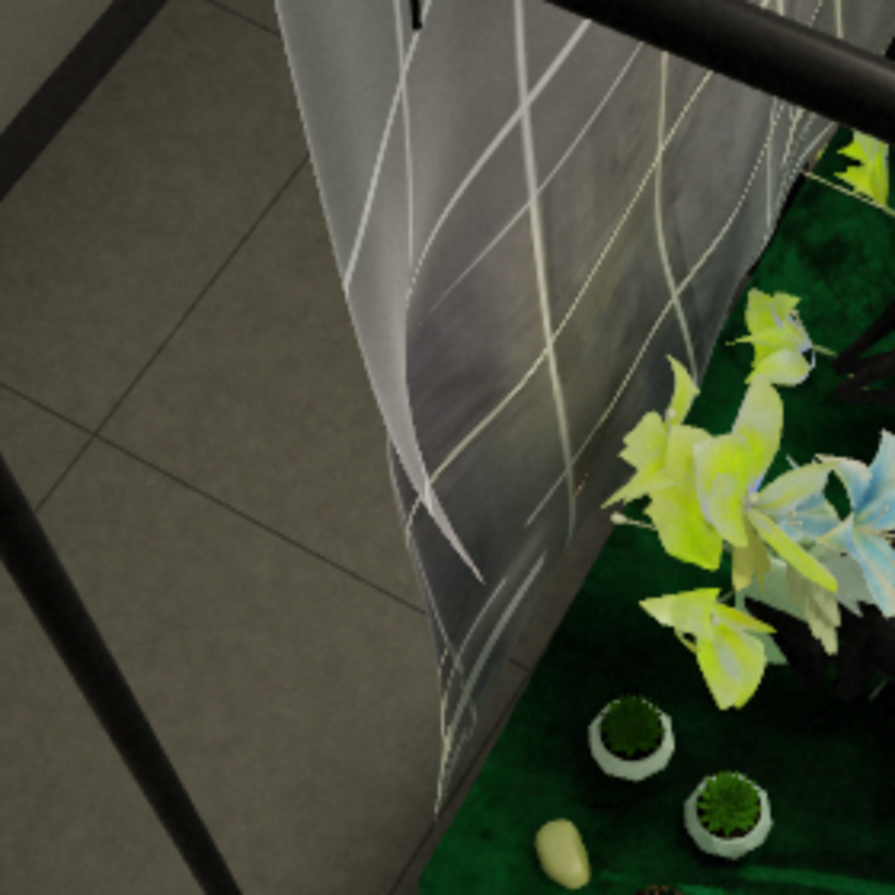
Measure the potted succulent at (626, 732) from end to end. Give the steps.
Real size ≈ 6.1 cm
Edges: (605, 706), (656, 770)
Size in pixels = √((656 − 605)² + (770 − 706)²) = 82 px
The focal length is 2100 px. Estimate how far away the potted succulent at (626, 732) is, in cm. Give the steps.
Distance from the camera = focal length × real size / size in pixels = 2100 × 6.1 / 82 = 156.2 cm
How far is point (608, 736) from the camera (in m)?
1.541
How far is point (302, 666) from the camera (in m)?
2.391
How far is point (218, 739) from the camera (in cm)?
235.0
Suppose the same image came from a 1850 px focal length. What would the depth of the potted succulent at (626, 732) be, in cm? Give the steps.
Distance from the camera = focal length × real size / size in pixels = 1850 × 6.1 / 82 = 137.6 cm
